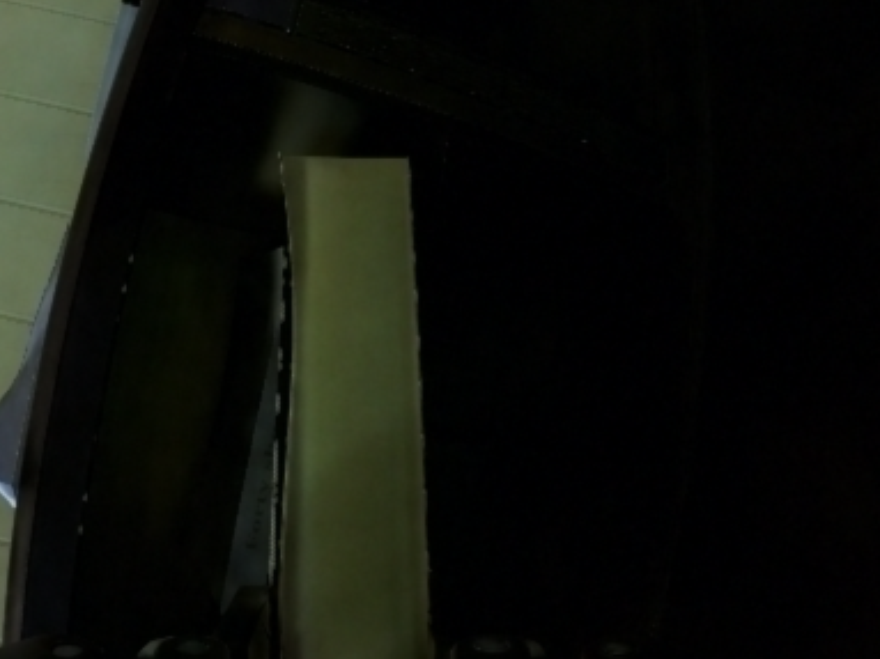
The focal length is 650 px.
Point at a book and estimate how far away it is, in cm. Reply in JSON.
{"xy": [377, 538], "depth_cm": 11.3}
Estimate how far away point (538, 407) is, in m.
0.356
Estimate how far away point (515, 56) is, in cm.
45.0
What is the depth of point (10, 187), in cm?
44.1
